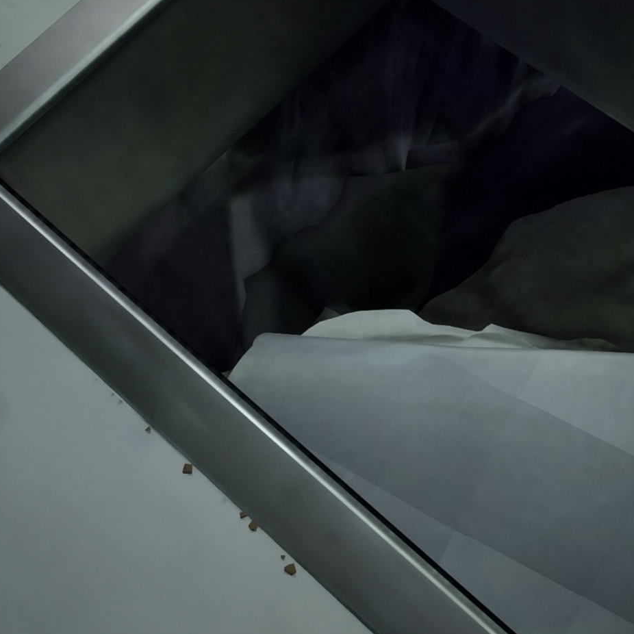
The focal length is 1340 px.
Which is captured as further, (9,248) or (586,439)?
(586,439)

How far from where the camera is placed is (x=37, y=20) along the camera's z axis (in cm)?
36.7

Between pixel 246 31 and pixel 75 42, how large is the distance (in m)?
0.06

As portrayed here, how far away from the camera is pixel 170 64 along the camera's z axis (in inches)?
15.06

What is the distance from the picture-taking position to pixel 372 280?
0.63 meters

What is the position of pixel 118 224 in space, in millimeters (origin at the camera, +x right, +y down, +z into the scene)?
(-61, -29, 412)

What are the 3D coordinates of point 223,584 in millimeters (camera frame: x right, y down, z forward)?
(-20, 57, 288)

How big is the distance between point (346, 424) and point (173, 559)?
0.498 ft

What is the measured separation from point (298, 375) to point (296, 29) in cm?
11.2

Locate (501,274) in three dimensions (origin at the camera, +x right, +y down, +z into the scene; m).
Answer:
(0.073, -0.017, 0.530)

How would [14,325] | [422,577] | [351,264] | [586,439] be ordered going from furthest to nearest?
[351,264] > [586,439] > [14,325] > [422,577]

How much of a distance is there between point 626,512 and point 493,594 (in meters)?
0.05

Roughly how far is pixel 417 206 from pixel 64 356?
1.088 ft

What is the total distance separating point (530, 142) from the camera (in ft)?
2.26

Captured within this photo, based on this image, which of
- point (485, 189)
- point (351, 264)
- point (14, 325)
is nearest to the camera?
point (14, 325)

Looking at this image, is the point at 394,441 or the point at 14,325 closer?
the point at 14,325

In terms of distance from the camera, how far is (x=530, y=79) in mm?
697

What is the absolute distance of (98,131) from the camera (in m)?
0.38

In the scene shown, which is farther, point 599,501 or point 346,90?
point 346,90

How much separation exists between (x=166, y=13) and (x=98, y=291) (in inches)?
3.54

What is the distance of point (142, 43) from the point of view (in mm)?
368

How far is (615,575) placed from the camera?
1.364ft

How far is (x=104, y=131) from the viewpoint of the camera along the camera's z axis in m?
0.38
